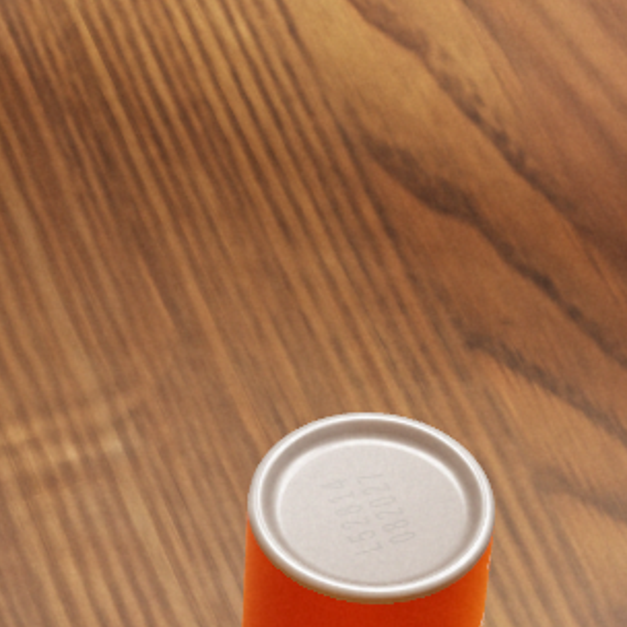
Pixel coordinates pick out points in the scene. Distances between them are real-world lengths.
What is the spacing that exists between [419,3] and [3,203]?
8.9 cm

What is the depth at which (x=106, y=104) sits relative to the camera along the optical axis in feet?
2.28

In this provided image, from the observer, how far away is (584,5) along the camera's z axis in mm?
719

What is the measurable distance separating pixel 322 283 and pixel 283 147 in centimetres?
3.3

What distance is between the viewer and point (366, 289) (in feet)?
2.19

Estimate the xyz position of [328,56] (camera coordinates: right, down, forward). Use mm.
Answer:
(3, -45, 707)

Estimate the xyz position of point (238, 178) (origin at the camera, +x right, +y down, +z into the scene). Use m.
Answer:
(-0.013, -0.023, 0.684)

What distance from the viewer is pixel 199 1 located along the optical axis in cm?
71.5

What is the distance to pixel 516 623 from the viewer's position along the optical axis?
2.029 feet

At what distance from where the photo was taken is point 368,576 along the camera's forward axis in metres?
0.45

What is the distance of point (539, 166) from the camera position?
690 mm

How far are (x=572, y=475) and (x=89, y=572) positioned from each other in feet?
0.26

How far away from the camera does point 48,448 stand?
639mm

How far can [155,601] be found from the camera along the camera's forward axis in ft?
2.03

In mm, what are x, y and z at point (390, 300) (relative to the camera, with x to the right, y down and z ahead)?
(13, -2, 666)
